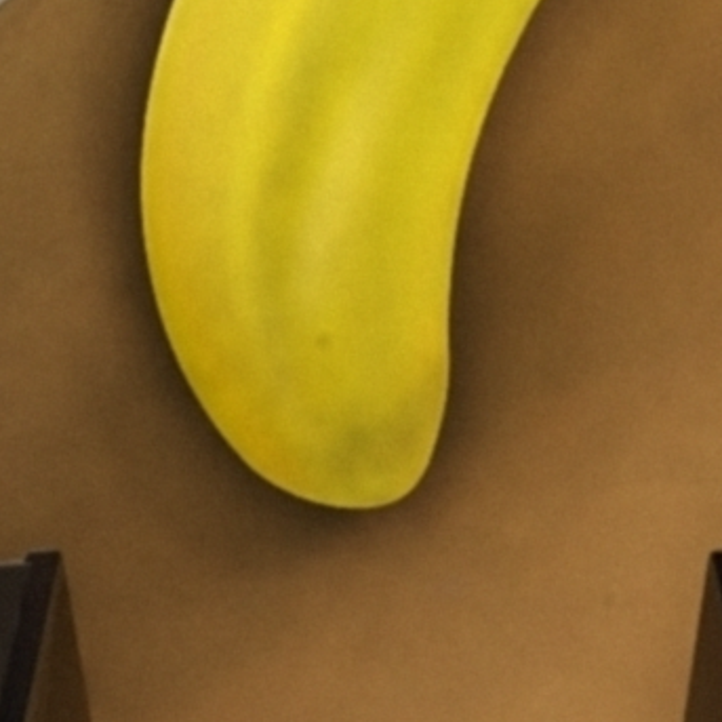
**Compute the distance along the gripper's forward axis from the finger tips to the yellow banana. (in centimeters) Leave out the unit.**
2.7

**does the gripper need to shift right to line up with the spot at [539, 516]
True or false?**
True

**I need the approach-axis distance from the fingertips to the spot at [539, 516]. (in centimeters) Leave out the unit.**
3.6

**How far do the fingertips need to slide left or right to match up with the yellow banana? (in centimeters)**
left 0.2

